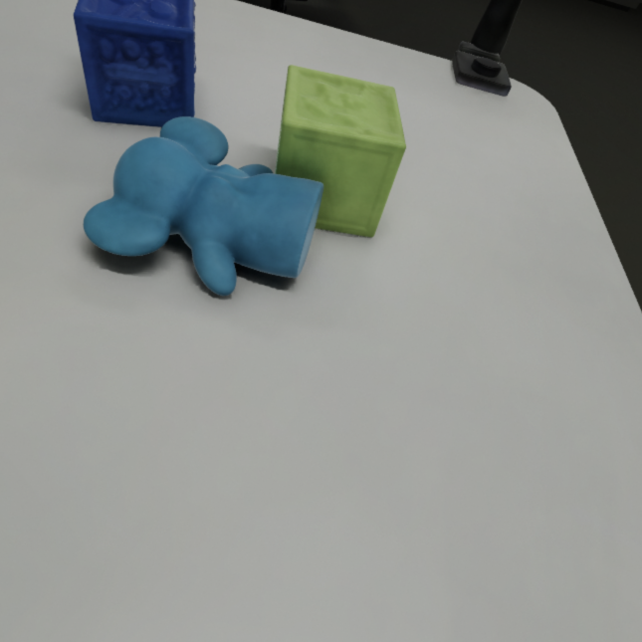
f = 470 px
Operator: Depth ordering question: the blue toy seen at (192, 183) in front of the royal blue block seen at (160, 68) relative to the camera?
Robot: Yep
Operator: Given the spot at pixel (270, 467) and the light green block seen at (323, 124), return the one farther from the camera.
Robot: The light green block seen at (323, 124)
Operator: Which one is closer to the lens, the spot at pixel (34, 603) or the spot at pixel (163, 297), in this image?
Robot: The spot at pixel (34, 603)
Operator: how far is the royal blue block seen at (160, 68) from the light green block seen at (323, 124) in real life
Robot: 0.106 m
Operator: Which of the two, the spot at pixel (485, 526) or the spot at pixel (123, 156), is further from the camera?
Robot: The spot at pixel (123, 156)
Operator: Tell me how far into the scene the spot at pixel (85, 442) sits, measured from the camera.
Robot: 0.152 m
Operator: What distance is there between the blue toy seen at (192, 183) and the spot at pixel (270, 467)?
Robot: 0.116 m
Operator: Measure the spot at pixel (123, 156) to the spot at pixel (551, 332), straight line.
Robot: 0.209 m
